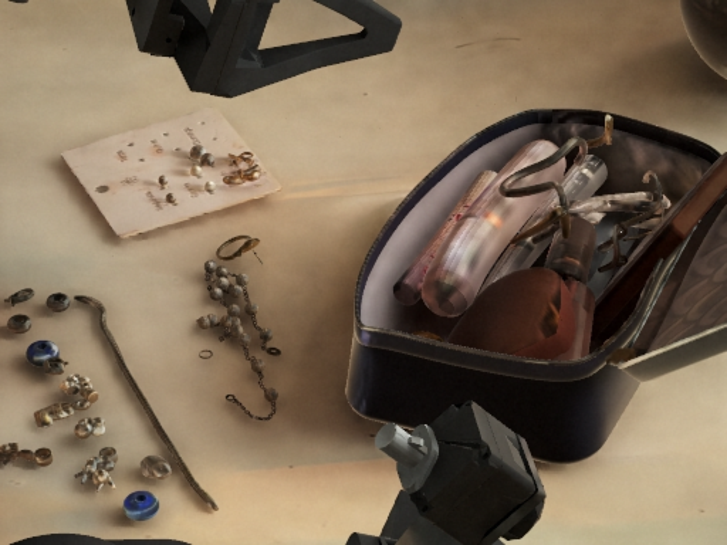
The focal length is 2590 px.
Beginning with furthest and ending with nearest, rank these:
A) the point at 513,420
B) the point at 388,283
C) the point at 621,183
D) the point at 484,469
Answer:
the point at 621,183 > the point at 388,283 > the point at 513,420 > the point at 484,469

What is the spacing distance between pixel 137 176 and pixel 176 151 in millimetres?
27

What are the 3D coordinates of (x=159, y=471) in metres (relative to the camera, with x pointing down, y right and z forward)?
(0.079, -0.081, 1.030)

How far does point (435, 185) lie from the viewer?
3.717 ft

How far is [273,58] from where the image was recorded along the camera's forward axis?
3.445 ft

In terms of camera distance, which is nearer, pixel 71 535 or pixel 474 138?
pixel 71 535

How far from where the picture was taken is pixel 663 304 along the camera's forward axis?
103.8 cm

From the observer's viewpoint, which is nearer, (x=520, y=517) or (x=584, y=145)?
(x=520, y=517)

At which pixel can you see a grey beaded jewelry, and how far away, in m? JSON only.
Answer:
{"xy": [234, 312], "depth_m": 1.119}

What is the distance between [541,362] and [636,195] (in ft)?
0.549

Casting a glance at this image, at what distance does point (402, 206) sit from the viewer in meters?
1.107

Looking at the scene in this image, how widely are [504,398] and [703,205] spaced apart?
4.85 inches

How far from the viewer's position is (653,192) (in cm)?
117.0

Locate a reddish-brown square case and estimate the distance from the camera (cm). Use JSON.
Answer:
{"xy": [675, 222], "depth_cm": 105.3}

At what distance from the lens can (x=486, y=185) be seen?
1.153 metres

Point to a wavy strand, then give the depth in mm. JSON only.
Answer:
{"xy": [564, 216], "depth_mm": 1085}

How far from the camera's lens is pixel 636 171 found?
1.168 metres

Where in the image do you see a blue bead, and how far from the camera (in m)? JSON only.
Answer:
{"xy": [144, 504], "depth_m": 1.008}

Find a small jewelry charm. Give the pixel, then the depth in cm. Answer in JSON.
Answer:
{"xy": [90, 429], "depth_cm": 104.7}

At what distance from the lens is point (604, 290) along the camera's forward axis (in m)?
1.104

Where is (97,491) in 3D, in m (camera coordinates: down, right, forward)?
(0.087, -0.105, 1.024)
